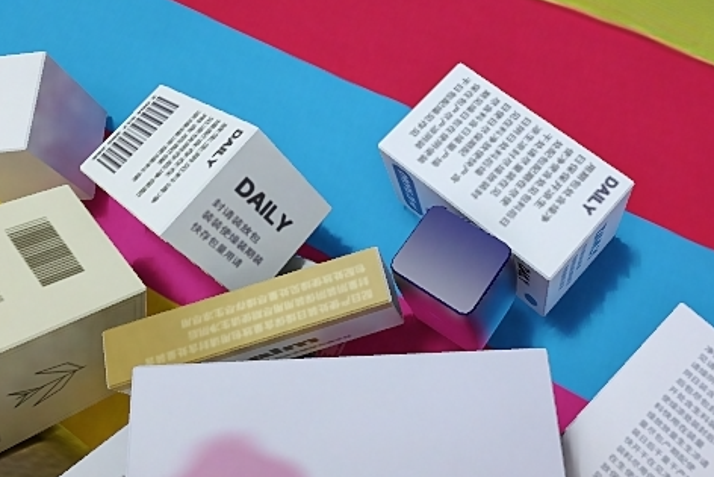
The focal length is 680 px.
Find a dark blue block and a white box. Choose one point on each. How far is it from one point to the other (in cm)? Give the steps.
Dark blue block: pixel (459, 256), depth ~ 18.5 cm
White box: pixel (206, 196), depth ~ 18.6 cm
Difference in the image plane ~ 7.1 cm
Depth difference = 18.6 - 18.5 = 0.1 cm
Total distance = sqrt(difference in the image plane**2 + depth difference**2) = sqrt(7.1**2 + 0.1**2) = 7.1 cm
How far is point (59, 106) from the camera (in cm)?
24.7
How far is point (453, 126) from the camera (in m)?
0.210
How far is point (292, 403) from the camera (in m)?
0.135
